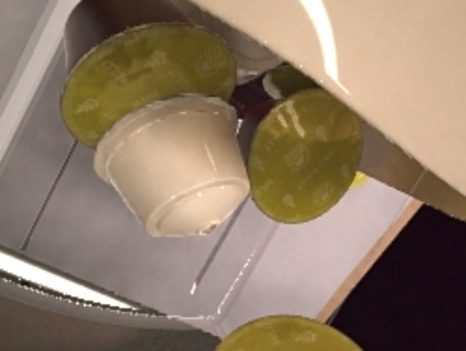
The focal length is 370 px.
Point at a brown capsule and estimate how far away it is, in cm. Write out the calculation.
Pixel: (153, 62)
Endpoints: (65, 79), (206, 28)
Apparent size = √((206 − 65)² + (79 − 28)²) = 150 px
Physical size ≈ 3.7 cm
Depth = focal length × physical size / apparent size = 370 × 3.7 / 150 = 9.1 cm
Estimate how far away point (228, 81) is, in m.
0.119
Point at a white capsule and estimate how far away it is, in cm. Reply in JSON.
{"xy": [196, 183], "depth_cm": 10.8}
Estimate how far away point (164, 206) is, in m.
0.109
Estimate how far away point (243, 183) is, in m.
0.122
